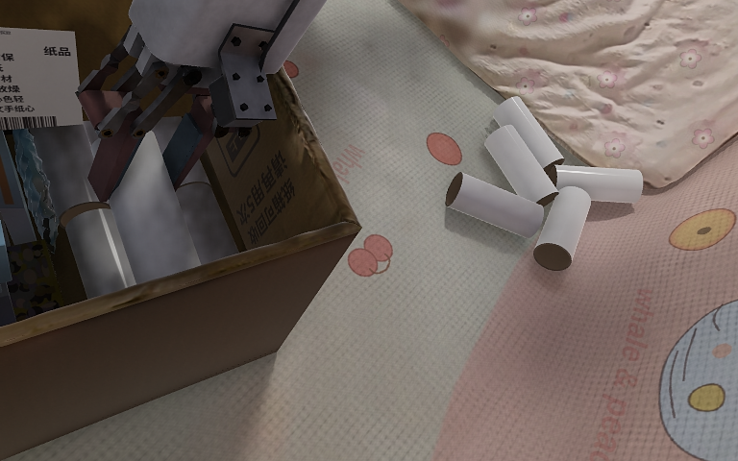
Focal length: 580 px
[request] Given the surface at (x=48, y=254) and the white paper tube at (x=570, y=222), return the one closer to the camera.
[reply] the surface at (x=48, y=254)
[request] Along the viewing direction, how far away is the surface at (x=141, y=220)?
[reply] 354 mm
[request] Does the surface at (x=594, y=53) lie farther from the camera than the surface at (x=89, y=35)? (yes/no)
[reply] yes
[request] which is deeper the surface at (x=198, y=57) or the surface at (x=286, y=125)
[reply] the surface at (x=286, y=125)
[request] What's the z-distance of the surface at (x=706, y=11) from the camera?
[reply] 728 mm
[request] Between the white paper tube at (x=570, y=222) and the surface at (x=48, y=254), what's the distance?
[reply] 501 mm
